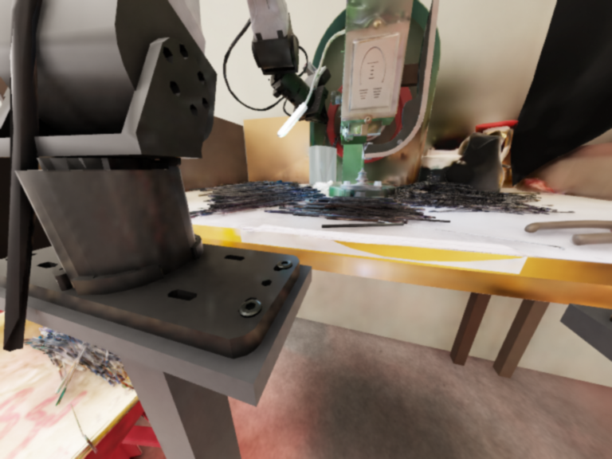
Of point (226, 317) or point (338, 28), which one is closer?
point (226, 317)

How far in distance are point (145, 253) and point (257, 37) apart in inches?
16.97

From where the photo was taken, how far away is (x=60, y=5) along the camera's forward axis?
7.7 centimetres

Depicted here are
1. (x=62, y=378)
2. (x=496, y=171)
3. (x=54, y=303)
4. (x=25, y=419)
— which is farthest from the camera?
(x=496, y=171)

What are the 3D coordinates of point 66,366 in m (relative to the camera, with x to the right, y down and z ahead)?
(-0.370, 0.212, 0.283)

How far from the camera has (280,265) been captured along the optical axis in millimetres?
112

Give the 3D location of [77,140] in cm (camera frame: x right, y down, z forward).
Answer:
(-10.0, -3.9, 8.0)

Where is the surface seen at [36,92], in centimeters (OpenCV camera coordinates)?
(-11.9, -6.0, 8.1)

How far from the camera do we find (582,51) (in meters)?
0.428

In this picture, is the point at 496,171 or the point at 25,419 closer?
the point at 25,419

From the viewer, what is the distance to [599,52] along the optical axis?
401 millimetres

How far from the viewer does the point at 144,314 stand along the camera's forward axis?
0.077 m

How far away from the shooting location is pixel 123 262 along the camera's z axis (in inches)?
3.62

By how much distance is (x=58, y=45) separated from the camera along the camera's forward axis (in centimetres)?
7.7

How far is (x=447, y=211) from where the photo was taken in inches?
11.07

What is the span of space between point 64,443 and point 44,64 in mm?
369

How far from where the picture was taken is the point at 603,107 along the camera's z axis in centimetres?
39.6

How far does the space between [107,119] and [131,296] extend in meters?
0.089

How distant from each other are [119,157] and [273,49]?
40.1cm

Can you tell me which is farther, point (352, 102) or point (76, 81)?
point (352, 102)

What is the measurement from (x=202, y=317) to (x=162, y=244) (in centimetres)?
5.4

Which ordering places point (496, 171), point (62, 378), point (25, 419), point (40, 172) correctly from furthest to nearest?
point (496, 171)
point (62, 378)
point (25, 419)
point (40, 172)

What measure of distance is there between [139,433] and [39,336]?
13.52 inches
